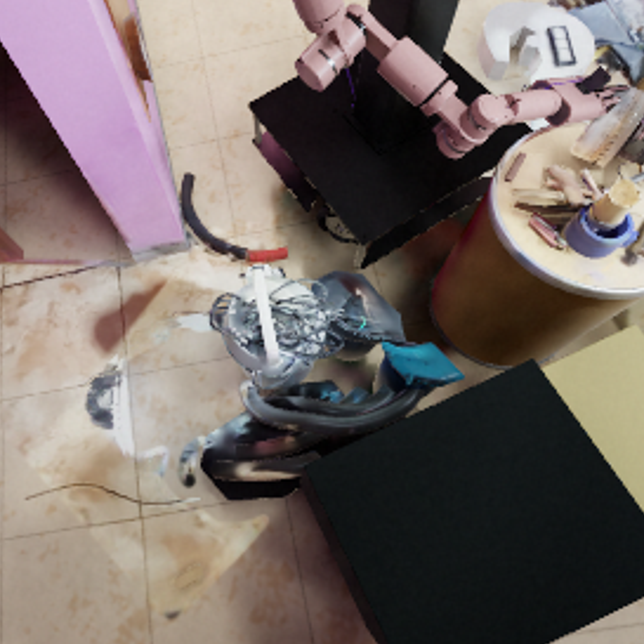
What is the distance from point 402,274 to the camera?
1761 millimetres

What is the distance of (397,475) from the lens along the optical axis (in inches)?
37.90

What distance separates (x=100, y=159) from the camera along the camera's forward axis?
1.194m

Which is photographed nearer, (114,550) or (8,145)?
(114,550)

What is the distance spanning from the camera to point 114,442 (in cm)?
153.9

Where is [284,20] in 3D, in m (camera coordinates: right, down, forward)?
(-0.160, -1.198, 2.090)

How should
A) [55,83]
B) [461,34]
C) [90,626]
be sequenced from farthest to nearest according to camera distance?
[461,34] → [90,626] → [55,83]

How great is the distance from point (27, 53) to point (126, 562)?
1.273 m

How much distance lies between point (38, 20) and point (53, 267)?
3.397 feet

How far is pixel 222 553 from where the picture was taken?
1.473m

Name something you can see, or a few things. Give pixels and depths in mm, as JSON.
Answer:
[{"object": "white robot vacuum", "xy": [496, 41], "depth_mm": 1961}, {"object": "large black box", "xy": [454, 498], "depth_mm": 958}]

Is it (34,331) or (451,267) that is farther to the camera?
(34,331)

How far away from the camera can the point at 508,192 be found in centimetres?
119.5

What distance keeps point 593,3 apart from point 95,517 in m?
2.373

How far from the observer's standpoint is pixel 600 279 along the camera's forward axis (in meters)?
1.141

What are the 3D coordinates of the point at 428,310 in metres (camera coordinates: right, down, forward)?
(0.293, -0.043, 1.728)

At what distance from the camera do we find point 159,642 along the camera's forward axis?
139.5 centimetres

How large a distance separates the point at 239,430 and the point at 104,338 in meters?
0.525
